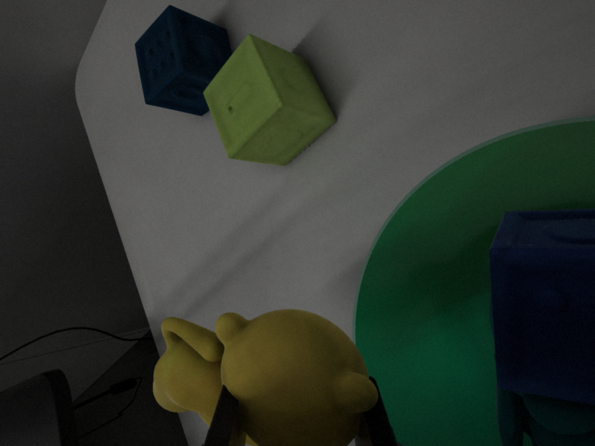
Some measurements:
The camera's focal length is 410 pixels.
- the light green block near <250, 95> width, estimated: 8.0 centimeters
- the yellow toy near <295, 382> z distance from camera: 10.8 centimeters
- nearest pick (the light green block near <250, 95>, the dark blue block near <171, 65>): The light green block
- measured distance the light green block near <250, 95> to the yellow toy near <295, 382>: 18.5 centimeters
